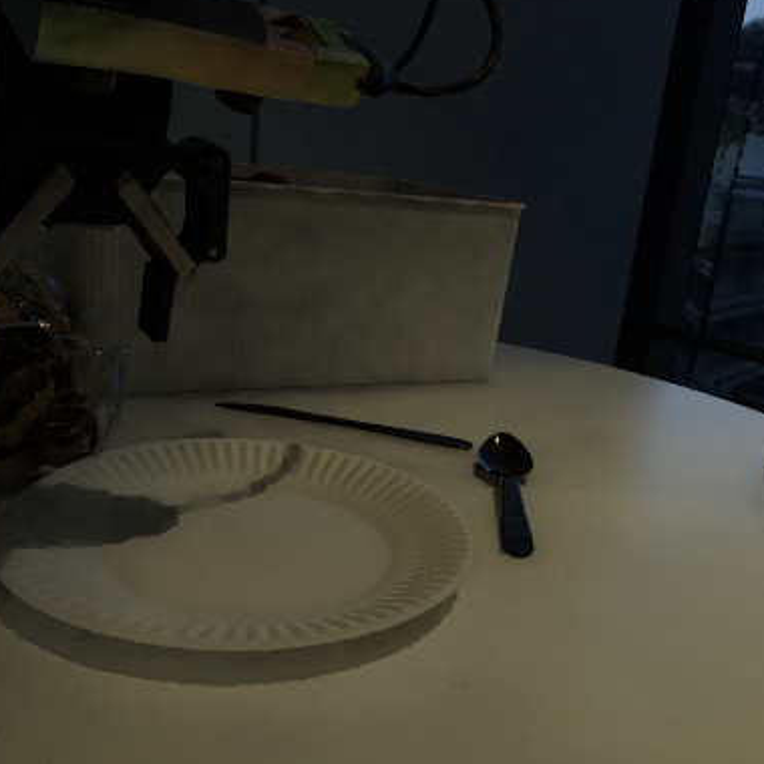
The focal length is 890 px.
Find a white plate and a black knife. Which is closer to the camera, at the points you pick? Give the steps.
White plate: pixel (155, 513), depth ≈ 46.1 cm
Black knife: pixel (270, 409), depth ≈ 64.8 cm
Depths: 46.1 < 64.8
Answer: white plate
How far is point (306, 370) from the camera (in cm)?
71.1
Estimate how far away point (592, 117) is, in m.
1.718
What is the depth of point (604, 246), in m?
1.871
